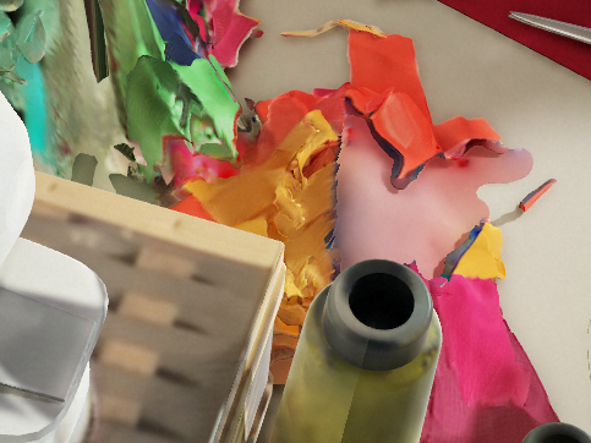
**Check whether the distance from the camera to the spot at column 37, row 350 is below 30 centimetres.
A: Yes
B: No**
B

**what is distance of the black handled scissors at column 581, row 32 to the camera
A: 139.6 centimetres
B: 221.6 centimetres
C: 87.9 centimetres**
C

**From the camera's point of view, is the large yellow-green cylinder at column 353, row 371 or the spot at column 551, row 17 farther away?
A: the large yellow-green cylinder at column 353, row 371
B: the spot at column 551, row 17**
B

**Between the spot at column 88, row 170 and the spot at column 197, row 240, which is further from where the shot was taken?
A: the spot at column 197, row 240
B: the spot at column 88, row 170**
B

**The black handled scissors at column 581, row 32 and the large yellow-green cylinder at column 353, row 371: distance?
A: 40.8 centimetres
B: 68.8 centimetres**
A

